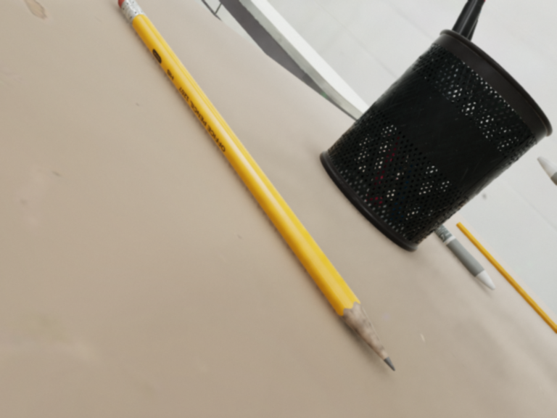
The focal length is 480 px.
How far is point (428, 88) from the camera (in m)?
0.243
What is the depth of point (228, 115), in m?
0.208
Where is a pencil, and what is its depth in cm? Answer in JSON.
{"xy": [325, 271], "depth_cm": 13.9}
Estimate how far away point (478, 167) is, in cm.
24.5
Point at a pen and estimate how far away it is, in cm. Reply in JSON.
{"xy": [549, 167], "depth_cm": 32.5}
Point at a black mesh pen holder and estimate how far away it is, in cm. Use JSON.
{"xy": [443, 143], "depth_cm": 24.0}
